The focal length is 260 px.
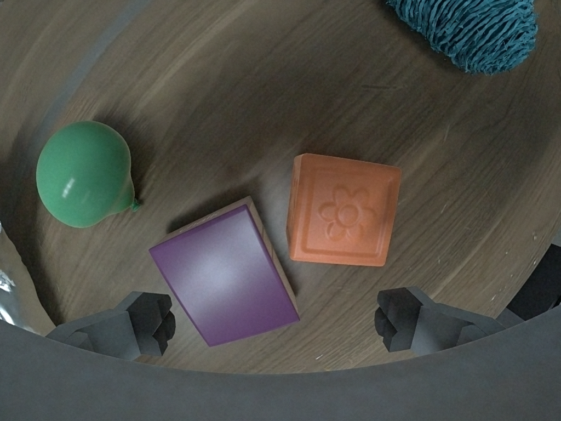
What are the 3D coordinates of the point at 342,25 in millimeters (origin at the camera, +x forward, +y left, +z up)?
(161, -46, 138)

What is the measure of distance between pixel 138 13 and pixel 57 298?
0.281 m

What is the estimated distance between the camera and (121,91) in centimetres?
16.5

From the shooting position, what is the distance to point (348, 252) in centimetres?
13.5

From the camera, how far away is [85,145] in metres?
0.116

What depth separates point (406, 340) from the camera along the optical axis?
0.074m

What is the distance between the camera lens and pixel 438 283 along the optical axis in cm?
20.0

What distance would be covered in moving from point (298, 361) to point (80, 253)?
0.716 feet

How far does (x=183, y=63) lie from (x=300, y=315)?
212mm

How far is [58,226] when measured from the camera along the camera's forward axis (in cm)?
18.3

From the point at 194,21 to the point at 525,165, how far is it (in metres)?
0.326

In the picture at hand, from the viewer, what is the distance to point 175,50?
0.161 meters

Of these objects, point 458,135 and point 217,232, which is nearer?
point 217,232

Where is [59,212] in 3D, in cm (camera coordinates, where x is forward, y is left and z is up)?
(11.7, 12.9, -0.1)

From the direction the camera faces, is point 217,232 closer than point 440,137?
Yes

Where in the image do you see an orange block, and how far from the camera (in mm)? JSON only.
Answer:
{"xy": [350, 227], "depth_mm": 132}

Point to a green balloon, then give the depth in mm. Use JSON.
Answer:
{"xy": [85, 181], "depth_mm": 117}

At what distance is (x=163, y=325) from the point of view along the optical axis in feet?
0.267
